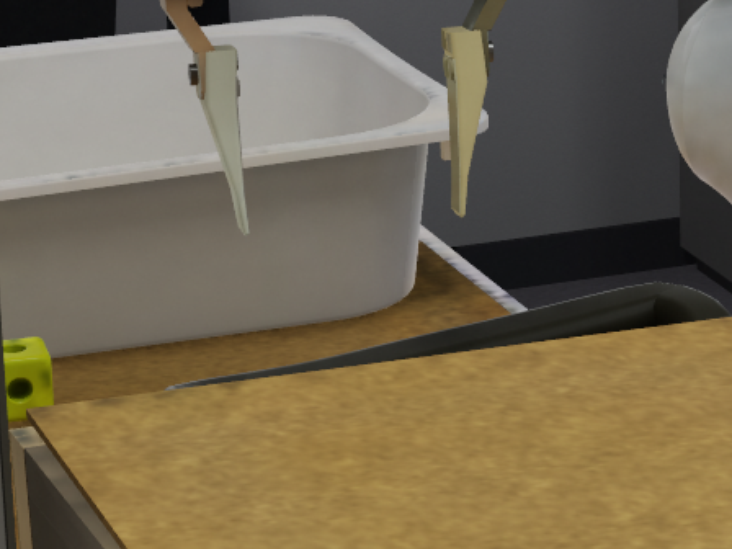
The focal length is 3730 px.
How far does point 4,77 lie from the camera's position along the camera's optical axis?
2.137 metres

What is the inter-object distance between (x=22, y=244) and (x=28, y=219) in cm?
1.3

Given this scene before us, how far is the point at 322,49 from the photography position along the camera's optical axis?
2154mm

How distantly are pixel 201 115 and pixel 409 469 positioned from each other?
1.079 metres

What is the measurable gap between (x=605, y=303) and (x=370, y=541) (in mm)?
405

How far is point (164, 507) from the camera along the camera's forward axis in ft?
3.574

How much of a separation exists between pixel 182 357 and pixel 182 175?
0.097 m

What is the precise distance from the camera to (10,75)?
2.138m

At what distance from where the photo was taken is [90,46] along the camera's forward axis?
7.057 ft

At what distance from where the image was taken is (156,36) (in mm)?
2167

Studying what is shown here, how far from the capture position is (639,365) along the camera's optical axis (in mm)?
1199

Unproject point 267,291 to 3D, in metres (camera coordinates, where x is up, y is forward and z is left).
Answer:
(-0.009, 1.950, 0.052)

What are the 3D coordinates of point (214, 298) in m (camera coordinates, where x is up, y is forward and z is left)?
(-0.012, 1.942, 0.079)

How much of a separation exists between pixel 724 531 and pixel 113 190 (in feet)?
2.905

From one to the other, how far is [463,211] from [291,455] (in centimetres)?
28.0

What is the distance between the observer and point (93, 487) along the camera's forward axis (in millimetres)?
1107

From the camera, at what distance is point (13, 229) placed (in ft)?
6.214

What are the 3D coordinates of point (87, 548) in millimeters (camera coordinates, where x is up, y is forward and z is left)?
(-80, 1088, 81)
